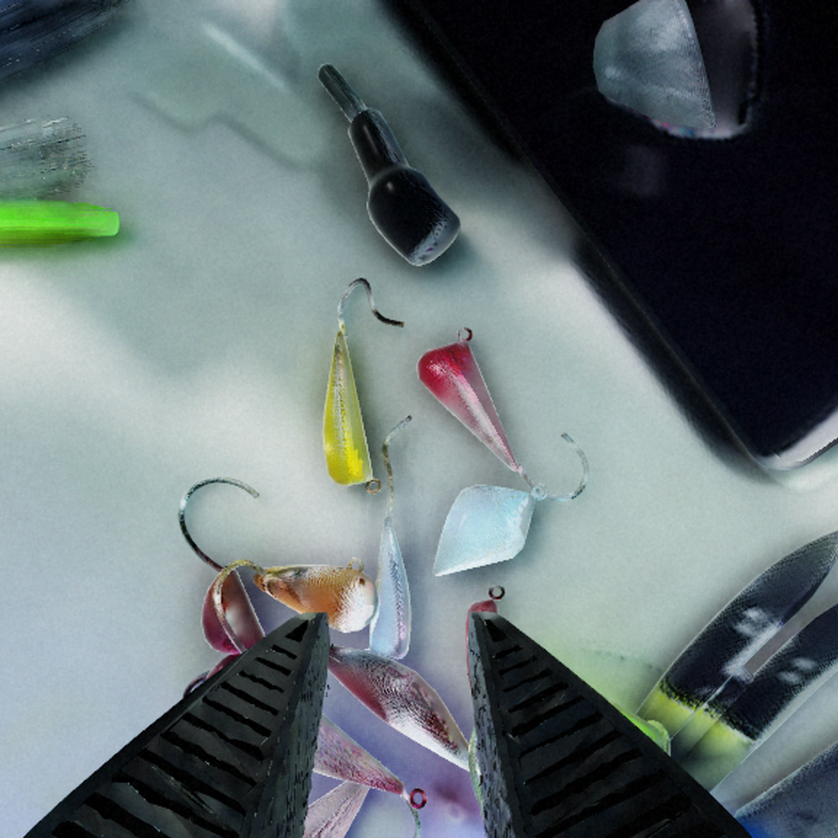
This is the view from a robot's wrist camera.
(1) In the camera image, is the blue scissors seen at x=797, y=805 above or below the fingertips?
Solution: below
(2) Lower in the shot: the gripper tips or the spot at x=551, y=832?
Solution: the spot at x=551, y=832
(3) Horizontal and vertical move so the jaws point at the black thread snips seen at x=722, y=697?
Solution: right by 83 mm / down by 62 mm
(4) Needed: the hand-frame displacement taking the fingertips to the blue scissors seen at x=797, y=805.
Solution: right by 101 mm / down by 82 mm / forward by 12 mm
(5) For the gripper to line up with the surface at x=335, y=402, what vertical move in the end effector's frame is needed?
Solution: up by 5 mm
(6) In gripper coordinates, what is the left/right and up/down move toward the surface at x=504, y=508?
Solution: right by 25 mm / down by 16 mm
